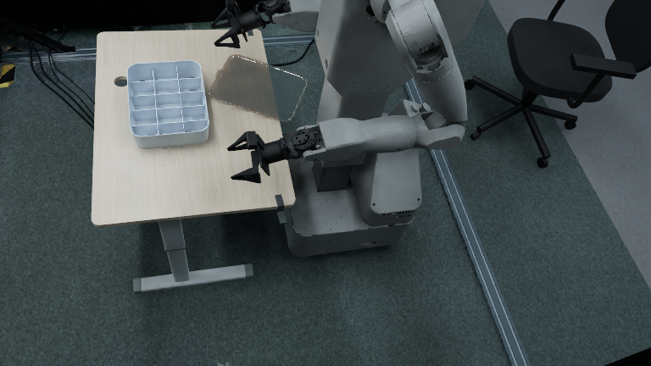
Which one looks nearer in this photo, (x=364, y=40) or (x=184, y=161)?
(x=364, y=40)

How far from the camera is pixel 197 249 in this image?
6.853 feet

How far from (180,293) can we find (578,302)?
5.579ft

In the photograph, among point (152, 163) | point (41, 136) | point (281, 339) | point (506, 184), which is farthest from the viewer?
point (506, 184)

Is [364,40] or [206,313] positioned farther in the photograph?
[206,313]

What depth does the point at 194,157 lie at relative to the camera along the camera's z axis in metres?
1.617

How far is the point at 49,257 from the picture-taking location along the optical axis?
1978mm

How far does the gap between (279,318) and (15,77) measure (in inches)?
67.41

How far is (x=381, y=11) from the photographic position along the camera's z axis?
3.938ft

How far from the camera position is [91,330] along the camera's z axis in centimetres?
185.6

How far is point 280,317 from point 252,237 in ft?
1.197

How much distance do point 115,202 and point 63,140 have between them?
990mm

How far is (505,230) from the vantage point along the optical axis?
2.377 m

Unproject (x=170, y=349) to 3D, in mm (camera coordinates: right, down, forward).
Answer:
(-568, 612, 1863)

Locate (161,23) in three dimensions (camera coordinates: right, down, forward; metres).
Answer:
(-0.887, -0.864, 2.741)

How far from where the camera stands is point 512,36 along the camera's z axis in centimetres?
240.3

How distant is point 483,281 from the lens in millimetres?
2190
